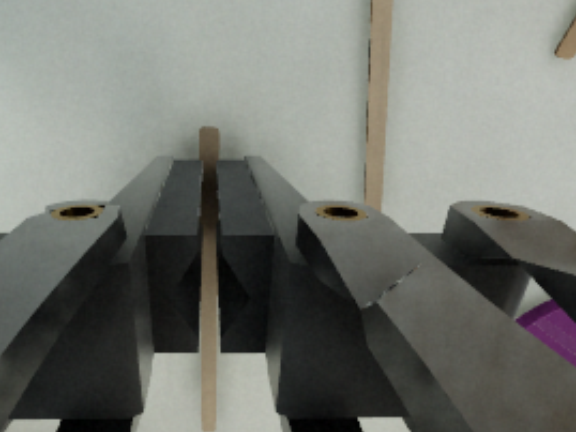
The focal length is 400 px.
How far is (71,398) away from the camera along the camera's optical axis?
0.05 metres

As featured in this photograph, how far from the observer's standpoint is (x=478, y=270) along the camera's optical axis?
0.166 ft

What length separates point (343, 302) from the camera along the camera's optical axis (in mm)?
49

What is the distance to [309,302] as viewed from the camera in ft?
0.16

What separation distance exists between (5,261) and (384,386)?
0.05m

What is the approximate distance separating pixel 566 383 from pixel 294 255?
29mm

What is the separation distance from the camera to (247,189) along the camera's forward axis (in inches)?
3.21

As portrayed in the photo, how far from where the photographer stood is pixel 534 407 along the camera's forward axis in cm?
2.2

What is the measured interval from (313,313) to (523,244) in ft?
0.07

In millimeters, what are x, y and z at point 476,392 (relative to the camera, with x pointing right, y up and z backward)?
(10, -10, -22)

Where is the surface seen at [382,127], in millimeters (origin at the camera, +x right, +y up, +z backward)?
(24, 23, -128)

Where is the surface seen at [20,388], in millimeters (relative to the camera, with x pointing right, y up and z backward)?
(-17, -11, -22)

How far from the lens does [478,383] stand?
2.3 centimetres

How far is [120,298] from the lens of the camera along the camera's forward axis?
0.144ft

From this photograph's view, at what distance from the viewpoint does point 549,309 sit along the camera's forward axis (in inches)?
6.16

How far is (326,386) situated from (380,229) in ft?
0.07
